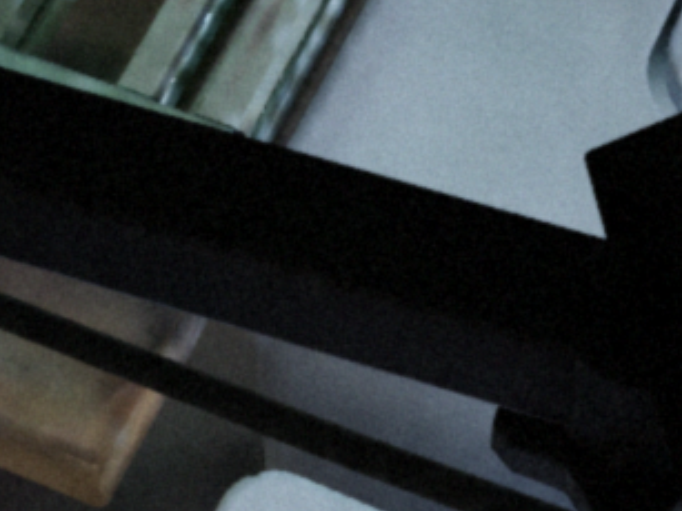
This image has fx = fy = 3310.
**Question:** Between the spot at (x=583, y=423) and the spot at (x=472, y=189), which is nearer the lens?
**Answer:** the spot at (x=583, y=423)

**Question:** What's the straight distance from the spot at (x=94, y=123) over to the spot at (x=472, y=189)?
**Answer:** roughly 0.481 metres

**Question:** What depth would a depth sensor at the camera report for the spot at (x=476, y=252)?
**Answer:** roughly 0.448 metres

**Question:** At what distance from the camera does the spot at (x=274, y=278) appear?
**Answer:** roughly 0.451 metres

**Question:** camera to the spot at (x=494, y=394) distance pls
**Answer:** roughly 0.457 metres

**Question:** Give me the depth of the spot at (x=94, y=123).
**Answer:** roughly 0.460 metres

